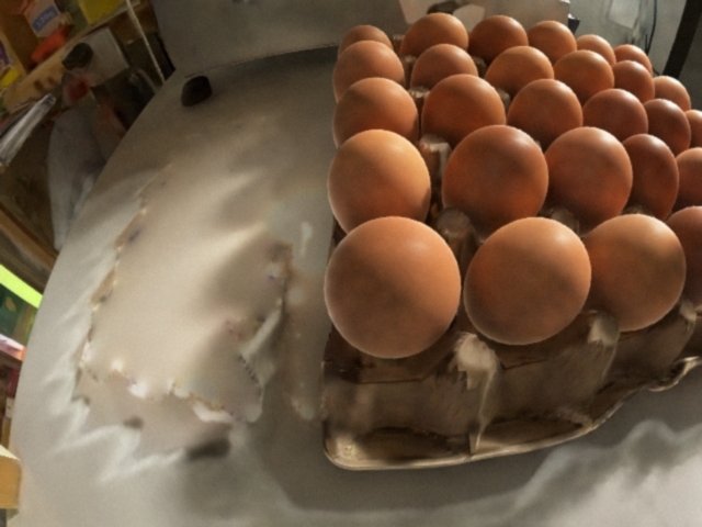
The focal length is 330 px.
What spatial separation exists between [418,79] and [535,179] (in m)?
0.106

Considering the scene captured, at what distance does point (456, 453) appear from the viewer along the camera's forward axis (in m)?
0.091

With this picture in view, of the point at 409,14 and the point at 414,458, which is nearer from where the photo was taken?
the point at 414,458

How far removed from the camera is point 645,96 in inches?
5.52

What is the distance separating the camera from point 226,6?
219 mm

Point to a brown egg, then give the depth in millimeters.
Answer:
(388, 286), 82 millimeters

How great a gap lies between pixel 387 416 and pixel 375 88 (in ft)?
0.448

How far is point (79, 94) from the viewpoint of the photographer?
0.345m

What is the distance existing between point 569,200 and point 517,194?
0.033 m

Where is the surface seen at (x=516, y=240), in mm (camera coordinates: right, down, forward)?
(49, -7, 90)

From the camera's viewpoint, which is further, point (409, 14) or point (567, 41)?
point (409, 14)

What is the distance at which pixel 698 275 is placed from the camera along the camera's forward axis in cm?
8.0

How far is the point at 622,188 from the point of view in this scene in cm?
9.9

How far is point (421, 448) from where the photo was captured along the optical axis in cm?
10.3

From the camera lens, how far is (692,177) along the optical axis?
0.101 m

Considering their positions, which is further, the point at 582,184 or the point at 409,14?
the point at 409,14

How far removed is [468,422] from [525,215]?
0.076 metres

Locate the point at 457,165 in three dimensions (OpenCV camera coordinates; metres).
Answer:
(0.040, -0.037, 0.115)
